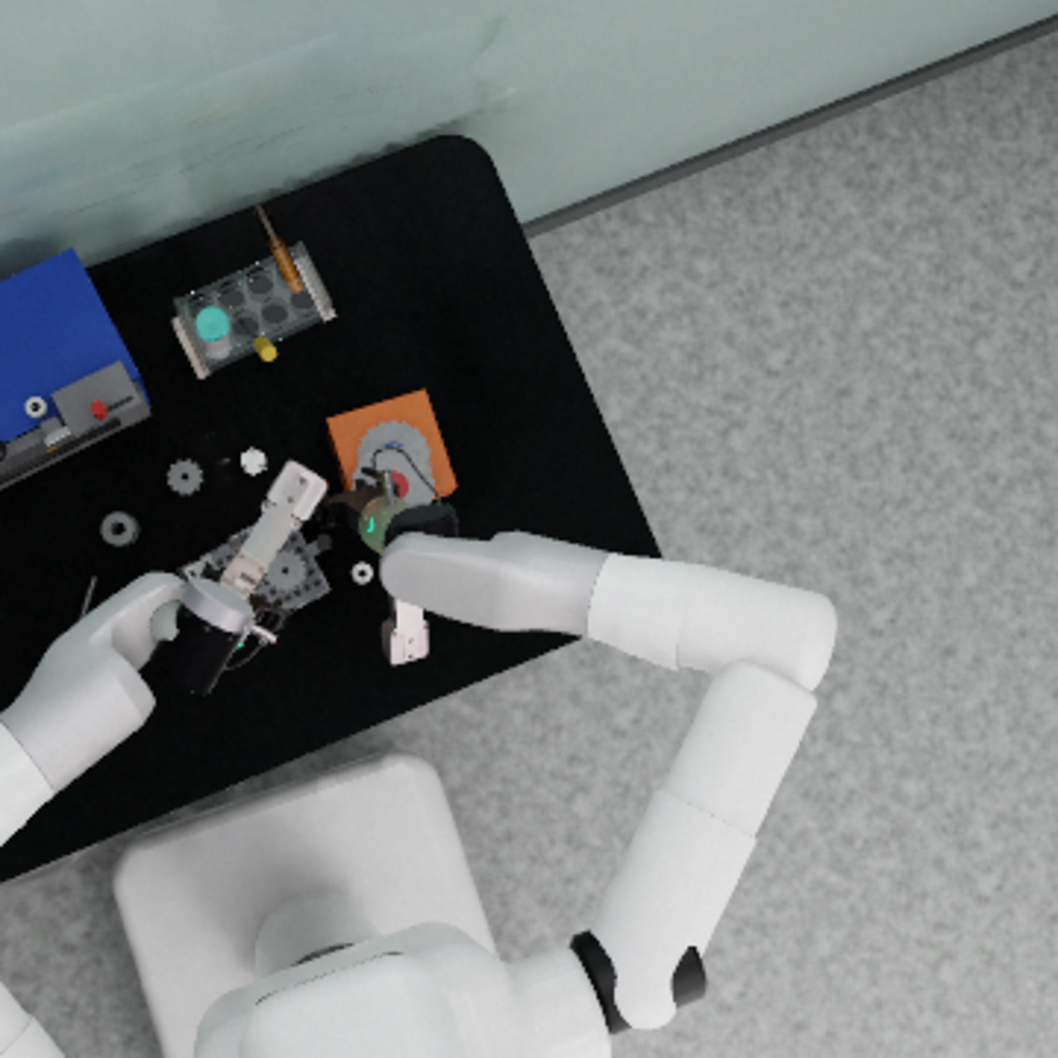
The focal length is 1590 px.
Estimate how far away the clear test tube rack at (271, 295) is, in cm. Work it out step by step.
True size ≈ 18.0 cm
Opposite edges: (179, 343), (319, 277)
Apparent size = √((319 - 179)² + (343 - 277)²) = 155 px
Distance from the camera = focal length · true size / apparent size = 1590 · 18.0 / 155 = 184.6 cm
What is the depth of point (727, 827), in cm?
126.3
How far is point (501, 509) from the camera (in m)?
1.799
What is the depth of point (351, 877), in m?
2.205
